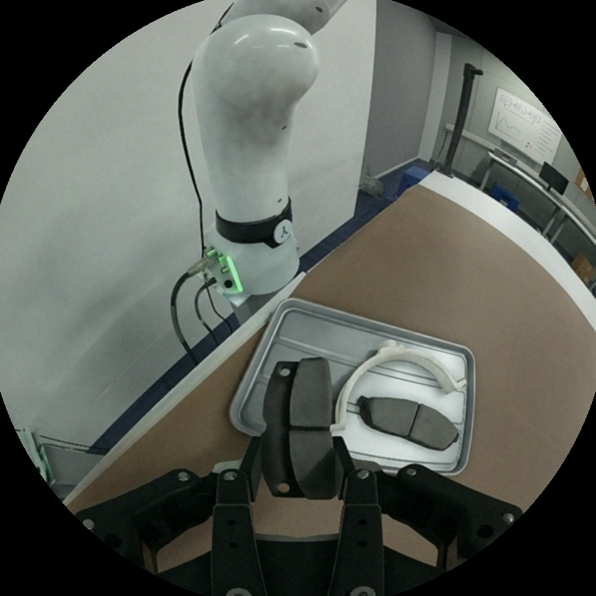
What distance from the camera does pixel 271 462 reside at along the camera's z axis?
9.6cm

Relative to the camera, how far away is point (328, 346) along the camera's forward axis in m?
0.21

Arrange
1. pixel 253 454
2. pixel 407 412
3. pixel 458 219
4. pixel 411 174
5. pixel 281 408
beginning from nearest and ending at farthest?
pixel 253 454 → pixel 281 408 → pixel 407 412 → pixel 458 219 → pixel 411 174

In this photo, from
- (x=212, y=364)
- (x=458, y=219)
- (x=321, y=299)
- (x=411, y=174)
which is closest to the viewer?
(x=212, y=364)

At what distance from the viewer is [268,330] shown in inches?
8.23

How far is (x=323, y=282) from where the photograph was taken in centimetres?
26.5

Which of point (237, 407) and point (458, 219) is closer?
point (237, 407)

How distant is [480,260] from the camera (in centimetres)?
29.5

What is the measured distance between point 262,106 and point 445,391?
30.7 centimetres

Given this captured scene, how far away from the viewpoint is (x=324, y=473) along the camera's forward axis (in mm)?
86

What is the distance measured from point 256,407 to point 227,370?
49 millimetres

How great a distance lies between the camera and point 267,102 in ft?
0.38

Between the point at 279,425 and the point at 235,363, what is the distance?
10.8cm

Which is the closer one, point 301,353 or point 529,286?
point 301,353

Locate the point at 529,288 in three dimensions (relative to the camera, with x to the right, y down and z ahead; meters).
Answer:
(0.475, -0.020, 0.256)

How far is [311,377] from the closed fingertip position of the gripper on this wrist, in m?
0.05

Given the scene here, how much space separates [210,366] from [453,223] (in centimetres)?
51.4

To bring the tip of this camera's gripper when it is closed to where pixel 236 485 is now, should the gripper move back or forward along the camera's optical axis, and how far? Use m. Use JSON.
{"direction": "back", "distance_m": 0.050}

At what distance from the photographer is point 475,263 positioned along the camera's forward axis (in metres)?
0.29

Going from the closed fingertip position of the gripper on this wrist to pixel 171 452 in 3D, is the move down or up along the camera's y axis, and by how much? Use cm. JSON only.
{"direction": "down", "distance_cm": 6.0}

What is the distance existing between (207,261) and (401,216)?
0.38 metres

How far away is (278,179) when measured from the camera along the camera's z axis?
0.24m

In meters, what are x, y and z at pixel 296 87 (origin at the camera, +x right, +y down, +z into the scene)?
(-0.001, -0.161, 0.108)

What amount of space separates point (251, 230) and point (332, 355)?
0.626ft

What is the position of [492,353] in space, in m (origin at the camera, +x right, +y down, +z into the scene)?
(0.254, 0.073, 0.193)

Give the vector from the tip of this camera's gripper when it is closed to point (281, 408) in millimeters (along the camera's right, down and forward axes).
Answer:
(-9, -24, 10)
